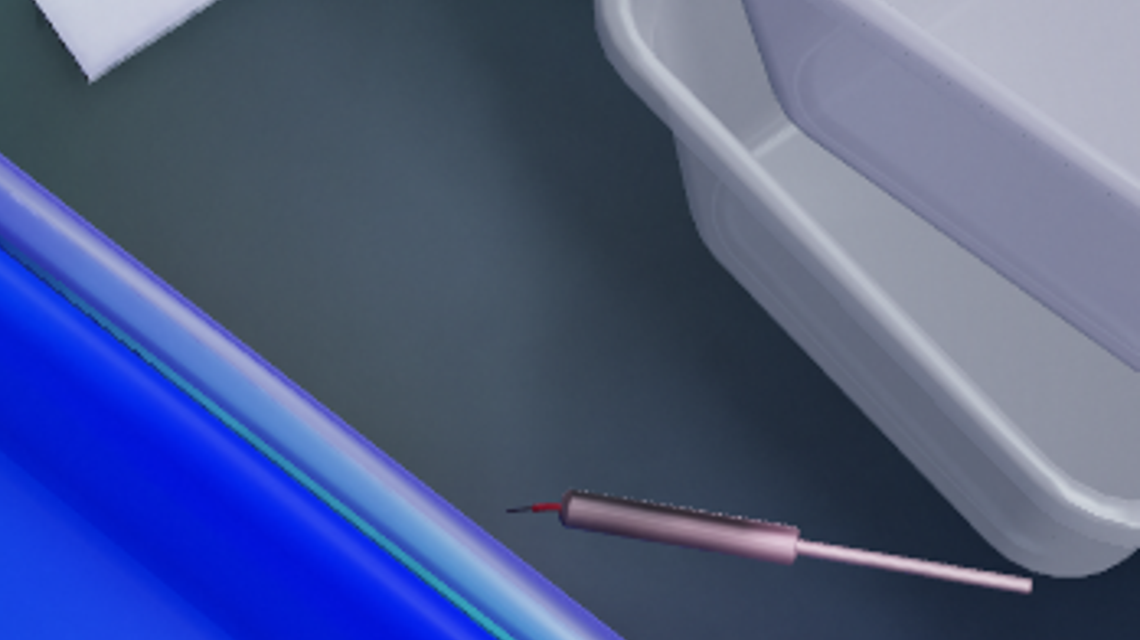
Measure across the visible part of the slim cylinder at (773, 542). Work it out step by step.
True size ≈ 7.6 cm
Endpoints: (538, 502), (1031, 586)
Size in the image = √((1031 - 538)² + (586 - 502)²) = 500 px
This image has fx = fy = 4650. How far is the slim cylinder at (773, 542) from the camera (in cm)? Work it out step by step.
Depth = focal length · true size / size in the image = 4650 · 7.6 / 500 = 70.7 cm
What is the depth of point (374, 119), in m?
0.813
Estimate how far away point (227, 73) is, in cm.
81.6
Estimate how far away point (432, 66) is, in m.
0.820
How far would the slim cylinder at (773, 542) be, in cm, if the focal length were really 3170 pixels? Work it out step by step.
Depth = focal length · true size / size in the image = 3170 · 7.6 / 500 = 48.2 cm
